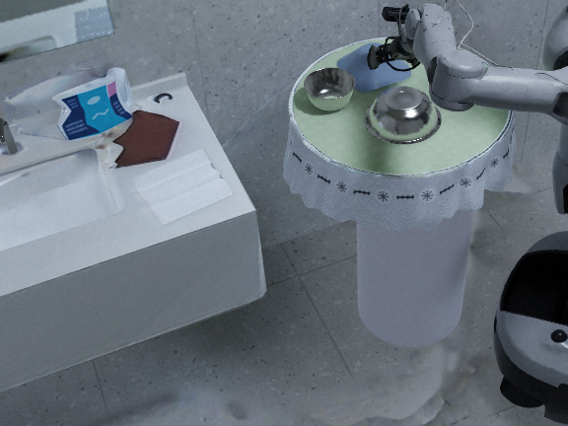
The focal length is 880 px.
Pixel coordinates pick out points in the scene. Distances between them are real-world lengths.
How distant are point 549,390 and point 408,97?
3.186ft

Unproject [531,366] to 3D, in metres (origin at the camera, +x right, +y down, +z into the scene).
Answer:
(0.727, 0.451, 2.597)

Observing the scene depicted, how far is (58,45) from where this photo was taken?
97.98 inches

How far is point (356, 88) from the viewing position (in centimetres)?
252.9

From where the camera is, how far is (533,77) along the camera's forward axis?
1.89 m

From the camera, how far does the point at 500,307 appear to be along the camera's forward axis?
277.8 cm

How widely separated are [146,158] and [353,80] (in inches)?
24.53

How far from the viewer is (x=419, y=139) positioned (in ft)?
7.75

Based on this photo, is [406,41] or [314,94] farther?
[314,94]

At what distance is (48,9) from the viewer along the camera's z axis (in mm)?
2404

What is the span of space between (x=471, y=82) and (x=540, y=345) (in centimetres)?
103.4

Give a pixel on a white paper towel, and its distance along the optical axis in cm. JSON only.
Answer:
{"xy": [183, 190], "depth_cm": 240.2}

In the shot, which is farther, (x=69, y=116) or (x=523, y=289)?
(x=523, y=289)

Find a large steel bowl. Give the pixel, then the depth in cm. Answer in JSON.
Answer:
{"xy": [388, 112], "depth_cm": 235.2}

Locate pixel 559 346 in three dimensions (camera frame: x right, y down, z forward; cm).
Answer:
(79.5, 38.5, 254.7)

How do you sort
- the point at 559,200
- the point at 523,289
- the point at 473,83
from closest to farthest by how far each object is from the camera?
1. the point at 473,83
2. the point at 559,200
3. the point at 523,289

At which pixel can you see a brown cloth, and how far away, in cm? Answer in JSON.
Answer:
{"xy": [154, 145], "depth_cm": 253.4}

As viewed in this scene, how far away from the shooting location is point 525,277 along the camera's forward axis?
9.545 feet

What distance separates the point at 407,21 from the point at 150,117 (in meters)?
0.86

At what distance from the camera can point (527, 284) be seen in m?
2.89
